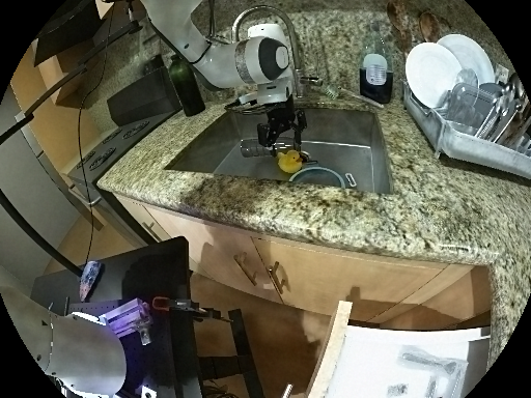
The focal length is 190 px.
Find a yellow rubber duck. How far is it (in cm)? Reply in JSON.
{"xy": [292, 165], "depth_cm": 55.5}
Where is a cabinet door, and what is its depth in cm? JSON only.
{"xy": [223, 249], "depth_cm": 52.7}
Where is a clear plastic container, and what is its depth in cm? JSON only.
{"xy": [465, 108], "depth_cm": 19.4}
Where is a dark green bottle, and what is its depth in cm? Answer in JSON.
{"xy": [185, 81], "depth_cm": 61.7}
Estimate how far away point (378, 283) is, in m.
0.361
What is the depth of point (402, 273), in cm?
29.6
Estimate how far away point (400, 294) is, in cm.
37.1
